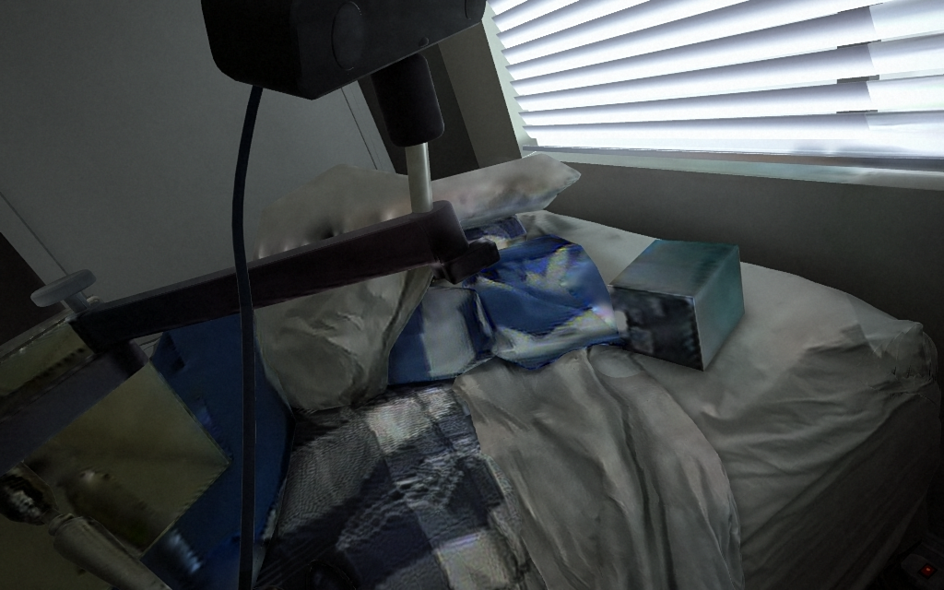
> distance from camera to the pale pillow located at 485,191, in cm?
About 104 centimetres
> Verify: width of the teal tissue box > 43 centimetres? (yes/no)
No
